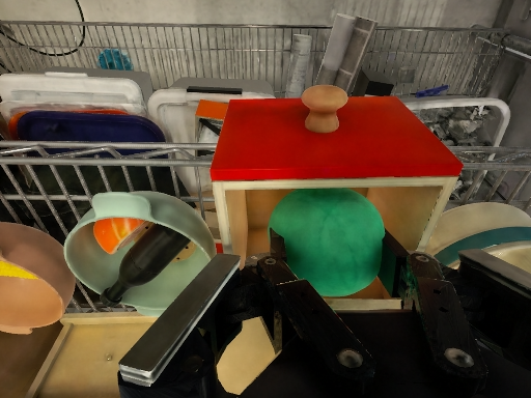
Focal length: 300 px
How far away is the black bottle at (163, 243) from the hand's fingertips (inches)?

5.1 inches

